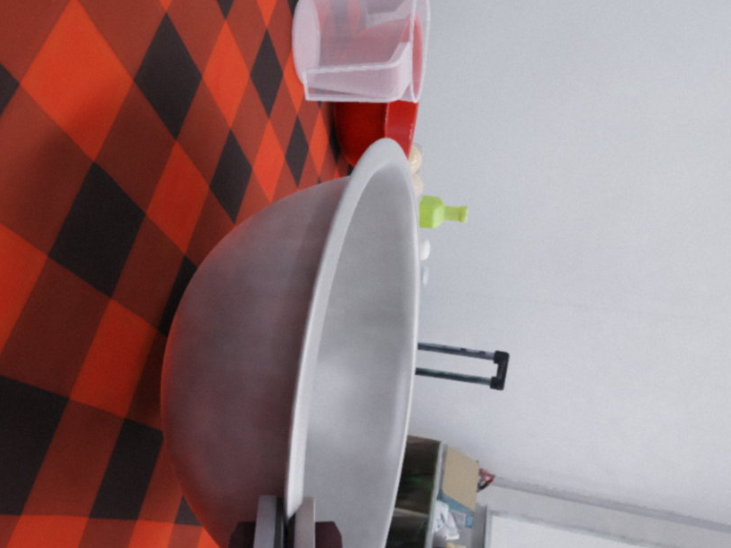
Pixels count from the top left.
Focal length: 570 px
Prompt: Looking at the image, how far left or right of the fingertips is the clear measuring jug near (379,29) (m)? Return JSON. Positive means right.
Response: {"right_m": 0.050}

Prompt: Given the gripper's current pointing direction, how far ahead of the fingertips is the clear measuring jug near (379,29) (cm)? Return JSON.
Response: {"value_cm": 25.4}

